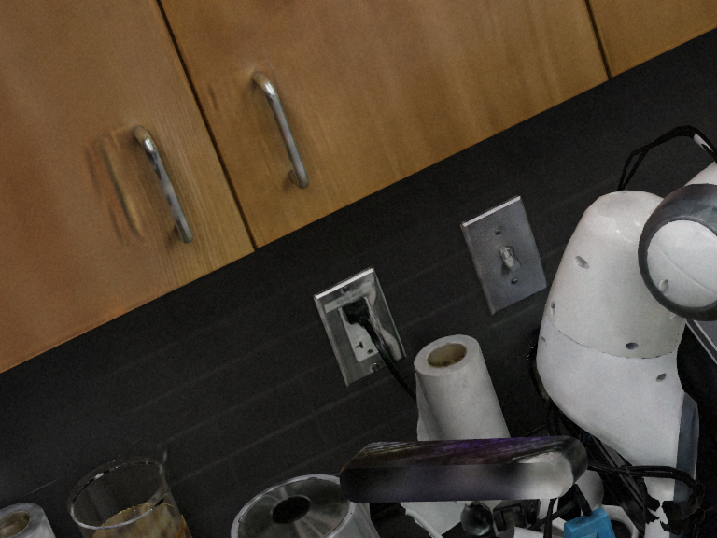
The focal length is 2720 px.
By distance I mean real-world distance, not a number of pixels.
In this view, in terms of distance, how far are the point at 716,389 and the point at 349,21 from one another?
591 mm

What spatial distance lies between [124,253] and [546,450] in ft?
1.798

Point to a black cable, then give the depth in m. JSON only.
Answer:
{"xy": [384, 353], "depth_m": 2.654}

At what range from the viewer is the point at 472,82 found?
230.1 cm

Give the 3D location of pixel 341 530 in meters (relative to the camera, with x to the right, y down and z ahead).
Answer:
(-0.015, 0.229, 2.391)

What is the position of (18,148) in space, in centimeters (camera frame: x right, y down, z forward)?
(-27.2, -9.6, 217.8)

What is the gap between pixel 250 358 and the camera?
2.681 meters

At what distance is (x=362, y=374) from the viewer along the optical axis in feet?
8.951

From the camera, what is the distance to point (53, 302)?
2243 millimetres

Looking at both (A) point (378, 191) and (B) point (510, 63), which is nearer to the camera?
(B) point (510, 63)

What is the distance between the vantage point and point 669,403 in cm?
215.6

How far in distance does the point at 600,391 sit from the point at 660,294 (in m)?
0.146

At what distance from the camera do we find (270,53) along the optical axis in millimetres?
2224

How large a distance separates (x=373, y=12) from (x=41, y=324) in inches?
14.80

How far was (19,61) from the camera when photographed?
2.148 meters

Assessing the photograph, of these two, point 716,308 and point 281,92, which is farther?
point 281,92

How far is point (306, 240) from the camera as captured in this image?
104.37 inches

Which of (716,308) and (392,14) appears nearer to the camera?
(716,308)
